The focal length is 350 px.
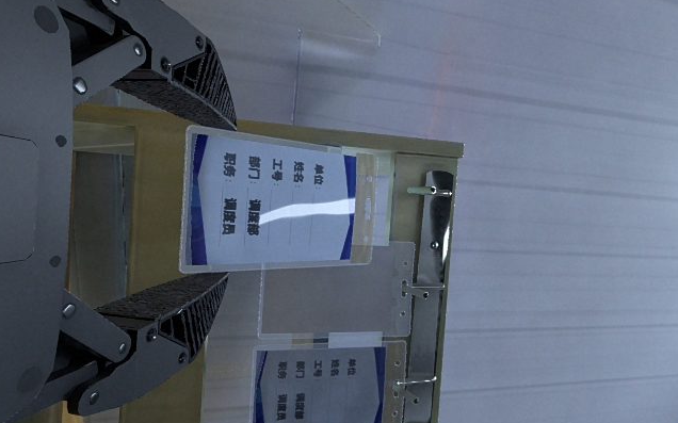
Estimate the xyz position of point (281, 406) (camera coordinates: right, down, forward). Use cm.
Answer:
(-4.0, 14.1, 25.7)

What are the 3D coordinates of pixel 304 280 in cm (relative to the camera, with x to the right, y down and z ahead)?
(-2.5, 5.1, 26.2)

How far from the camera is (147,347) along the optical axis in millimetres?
120

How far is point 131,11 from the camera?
103 millimetres

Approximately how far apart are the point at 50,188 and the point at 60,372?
5.8cm

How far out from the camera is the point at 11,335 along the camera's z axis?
0.210 ft

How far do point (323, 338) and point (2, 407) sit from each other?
227mm

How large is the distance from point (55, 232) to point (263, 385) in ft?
0.72

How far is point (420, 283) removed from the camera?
0.939ft

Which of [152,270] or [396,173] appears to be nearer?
[152,270]

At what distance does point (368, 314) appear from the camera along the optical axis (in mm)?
271

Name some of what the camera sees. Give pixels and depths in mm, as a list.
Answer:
- id card (305, 404): 260 mm

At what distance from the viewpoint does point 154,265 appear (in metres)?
0.25

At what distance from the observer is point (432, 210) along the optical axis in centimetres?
29.2

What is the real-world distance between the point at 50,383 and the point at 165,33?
10.7 cm

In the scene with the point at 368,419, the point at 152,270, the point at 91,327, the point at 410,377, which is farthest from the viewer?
the point at 410,377

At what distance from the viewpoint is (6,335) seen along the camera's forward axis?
0.06m

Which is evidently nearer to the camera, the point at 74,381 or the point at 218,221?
the point at 74,381
